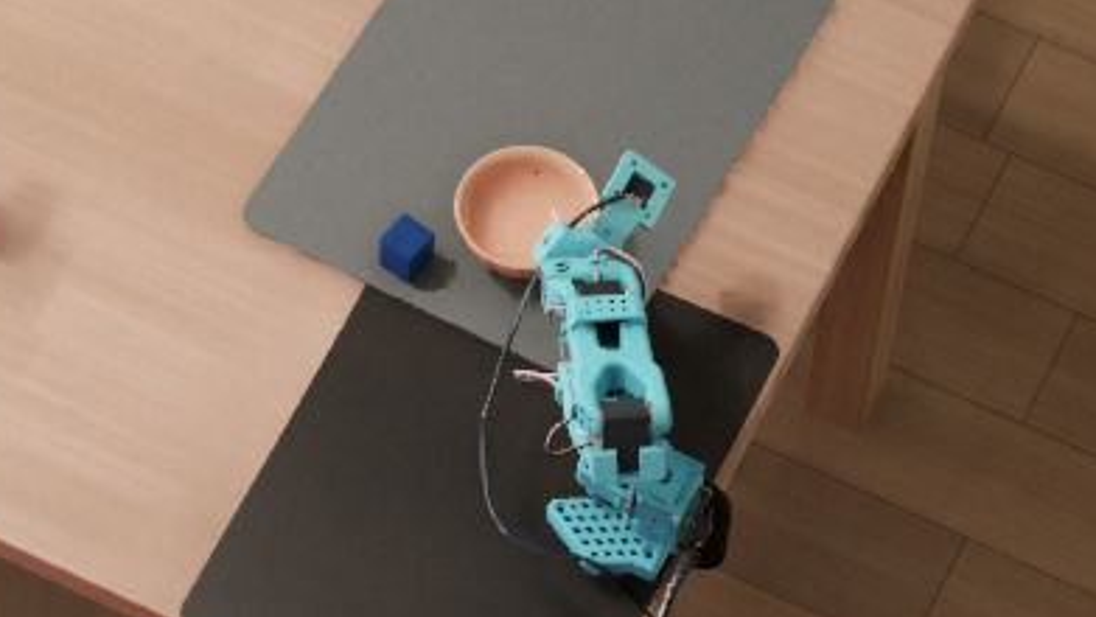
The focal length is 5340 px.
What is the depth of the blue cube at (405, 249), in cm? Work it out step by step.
True size: about 4.1 cm
Opposite edges: (389, 268), (426, 227)
Apparent size = sqrt((426 - 389)^2 + (268 - 227)^2) = 55 px
Distance = focal length * true size / apparent size = 5340 * 4.1 / 55 = 398.1 cm
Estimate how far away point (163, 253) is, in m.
3.84
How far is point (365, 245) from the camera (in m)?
3.84
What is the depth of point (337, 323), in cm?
381.5
